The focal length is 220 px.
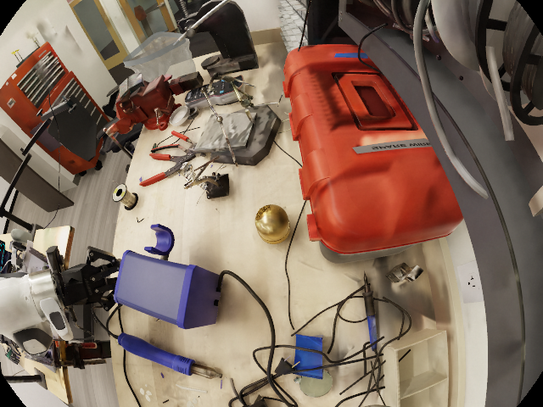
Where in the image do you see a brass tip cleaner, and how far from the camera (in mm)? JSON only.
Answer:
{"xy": [278, 228], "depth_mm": 387}

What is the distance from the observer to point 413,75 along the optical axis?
0.526 feet

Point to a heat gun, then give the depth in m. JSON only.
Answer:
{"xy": [168, 361], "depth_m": 0.316}

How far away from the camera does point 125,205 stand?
515 millimetres

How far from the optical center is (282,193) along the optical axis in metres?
0.49

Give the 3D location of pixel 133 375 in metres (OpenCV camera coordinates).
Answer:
(-0.323, 0.402, 0.330)

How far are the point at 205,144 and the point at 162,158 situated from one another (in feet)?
0.51

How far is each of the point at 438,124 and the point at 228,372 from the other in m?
0.49

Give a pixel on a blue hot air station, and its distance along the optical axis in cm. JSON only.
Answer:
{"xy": [180, 293], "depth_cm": 27.9}

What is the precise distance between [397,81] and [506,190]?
17.1 centimetres

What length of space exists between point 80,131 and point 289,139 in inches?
64.03

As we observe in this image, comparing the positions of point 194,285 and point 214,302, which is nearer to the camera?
point 194,285

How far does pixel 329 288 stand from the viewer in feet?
1.27

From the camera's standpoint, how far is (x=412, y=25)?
18.8cm

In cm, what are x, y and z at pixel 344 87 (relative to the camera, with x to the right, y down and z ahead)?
(11.7, -18.7, 30.8)

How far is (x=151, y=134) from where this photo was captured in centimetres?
64.6

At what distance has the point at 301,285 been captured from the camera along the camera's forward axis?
1.304 ft

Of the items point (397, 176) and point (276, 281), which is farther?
point (276, 281)

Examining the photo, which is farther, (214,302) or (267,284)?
(267,284)

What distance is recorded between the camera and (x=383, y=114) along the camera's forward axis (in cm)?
29.7
